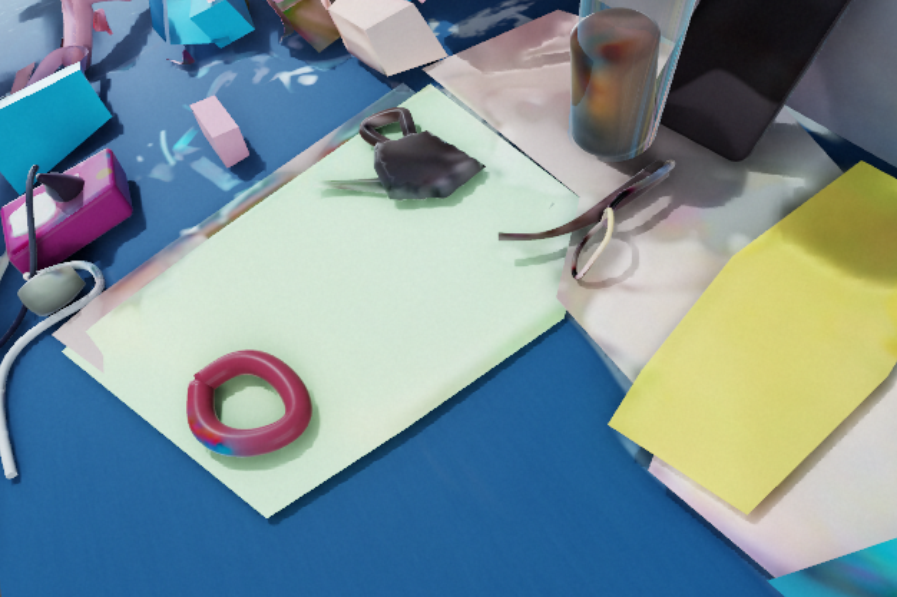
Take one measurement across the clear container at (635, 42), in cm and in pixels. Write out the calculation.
Physical size: about 6.9 cm
Edges: (571, 32), (680, 50)
Size in pixels = sqrt((680 - 571)^2 + (50 - 32)^2) = 110 px
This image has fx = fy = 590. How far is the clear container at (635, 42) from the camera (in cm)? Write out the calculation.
Depth = focal length * physical size / size in pixels = 590 * 6.9 / 110 = 37.0 cm
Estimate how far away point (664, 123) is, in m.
0.430
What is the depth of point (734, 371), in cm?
31.4
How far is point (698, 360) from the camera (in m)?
0.320
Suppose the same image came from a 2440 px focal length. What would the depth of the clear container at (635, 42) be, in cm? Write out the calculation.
Depth = focal length * physical size / size in pixels = 2440 * 6.9 / 110 = 153.1 cm
